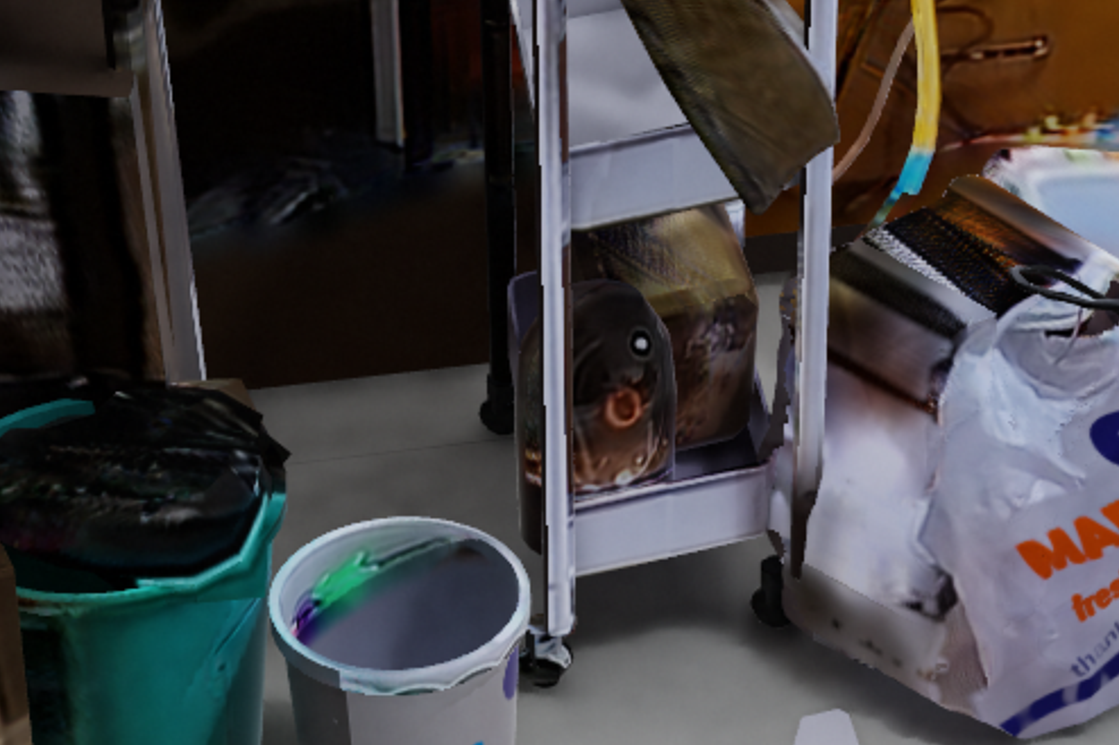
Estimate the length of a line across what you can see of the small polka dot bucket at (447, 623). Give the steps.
Physical size ≈ 15.5 cm
Edge pixels: (289, 691), (515, 691)
Apparent size = 515 - 289 = 226 px
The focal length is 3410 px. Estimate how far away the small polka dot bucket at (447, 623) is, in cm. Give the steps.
Distance = focal length * physical size / apparent size = 3410 * 15.5 / 226 = 233.9 cm
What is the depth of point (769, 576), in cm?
255.6
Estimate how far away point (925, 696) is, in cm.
244.9
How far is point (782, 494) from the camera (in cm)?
251.7
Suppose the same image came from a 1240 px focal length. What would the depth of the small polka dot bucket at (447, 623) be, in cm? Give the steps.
Distance = focal length * physical size / apparent size = 1240 * 15.5 / 226 = 85.0 cm
